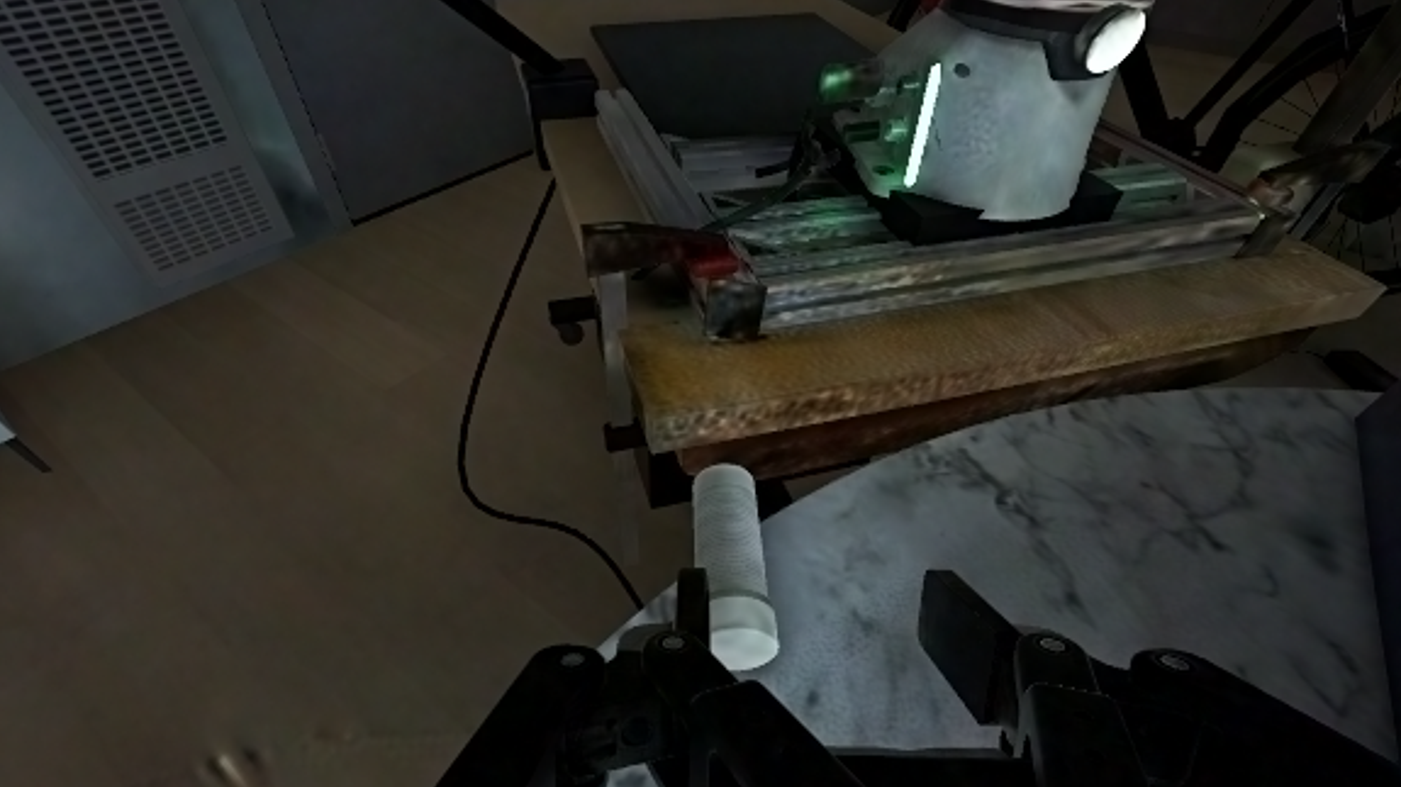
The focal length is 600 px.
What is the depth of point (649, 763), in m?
0.116
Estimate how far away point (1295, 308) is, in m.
0.475
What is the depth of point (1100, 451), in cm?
32.1
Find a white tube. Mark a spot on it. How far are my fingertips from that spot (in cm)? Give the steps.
Where the fingertips would meet: pixel (808, 594), depth ≈ 16.6 cm
White tube: pixel (727, 500), depth ≈ 25.8 cm
Ahead = object depth - fingertip depth = 25.8 - 16.6 = 9.2 cm
Right of the fingertips ≈ -1.6 cm
Down from the fingertips ≈ -2.3 cm
Straight-line distance = √(ahead² + right² + down²) = √(9.2² + (-1.6)² + (-2.3)²) = 9.6 cm
